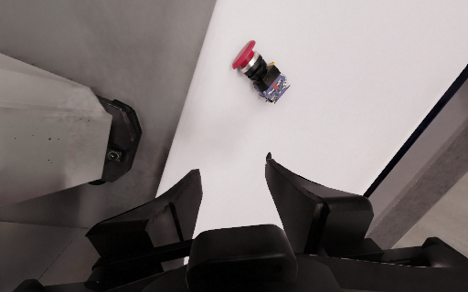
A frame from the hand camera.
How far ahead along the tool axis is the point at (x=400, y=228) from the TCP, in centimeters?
Roughly 7.2 cm
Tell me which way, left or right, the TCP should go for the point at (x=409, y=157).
Right
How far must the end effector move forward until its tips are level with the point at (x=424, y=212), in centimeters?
Roughly 6.9 cm
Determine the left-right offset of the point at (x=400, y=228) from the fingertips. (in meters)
Right: 0.352 m
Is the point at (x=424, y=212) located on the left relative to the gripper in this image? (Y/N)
N
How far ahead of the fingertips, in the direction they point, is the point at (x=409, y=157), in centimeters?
Roughly 15.2 cm
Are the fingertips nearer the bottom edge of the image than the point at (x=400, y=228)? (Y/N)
N
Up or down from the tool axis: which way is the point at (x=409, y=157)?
Down
